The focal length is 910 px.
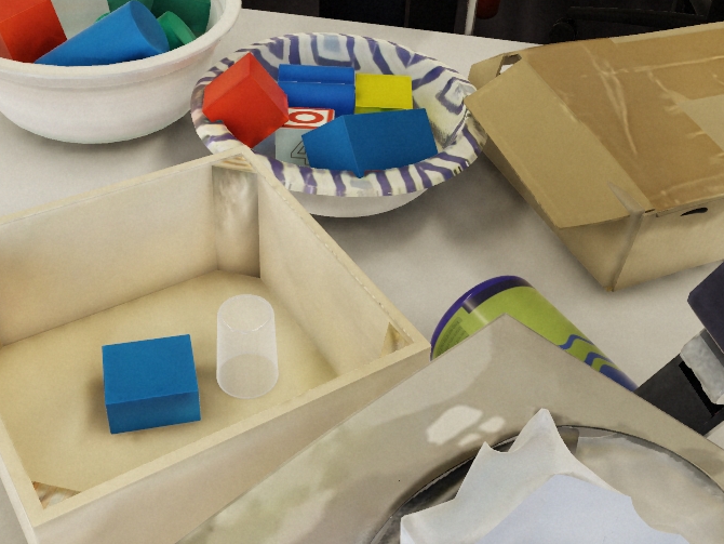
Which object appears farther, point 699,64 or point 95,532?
point 699,64

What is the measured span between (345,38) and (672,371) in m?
0.306

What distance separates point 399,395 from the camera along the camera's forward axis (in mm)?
189

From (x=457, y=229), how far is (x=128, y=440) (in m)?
0.190

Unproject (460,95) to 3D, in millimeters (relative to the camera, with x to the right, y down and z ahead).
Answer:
(51, -90, 463)

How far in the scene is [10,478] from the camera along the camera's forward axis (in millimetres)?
252

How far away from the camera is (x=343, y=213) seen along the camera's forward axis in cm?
42.6

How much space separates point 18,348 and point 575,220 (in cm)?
23.4

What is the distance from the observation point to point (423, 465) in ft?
0.572

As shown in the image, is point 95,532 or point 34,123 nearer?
point 95,532

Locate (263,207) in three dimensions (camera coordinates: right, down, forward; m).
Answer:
(-0.040, -0.026, 0.370)

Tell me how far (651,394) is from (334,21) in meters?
0.406

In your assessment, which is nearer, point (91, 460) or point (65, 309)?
point (91, 460)

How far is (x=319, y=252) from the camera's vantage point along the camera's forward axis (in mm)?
337

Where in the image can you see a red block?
[258, 100]

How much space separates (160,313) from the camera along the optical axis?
0.381 m

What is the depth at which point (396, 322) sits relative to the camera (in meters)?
0.303

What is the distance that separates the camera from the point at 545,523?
0.146m

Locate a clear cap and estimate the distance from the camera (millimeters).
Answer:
(245, 350), 333 millimeters
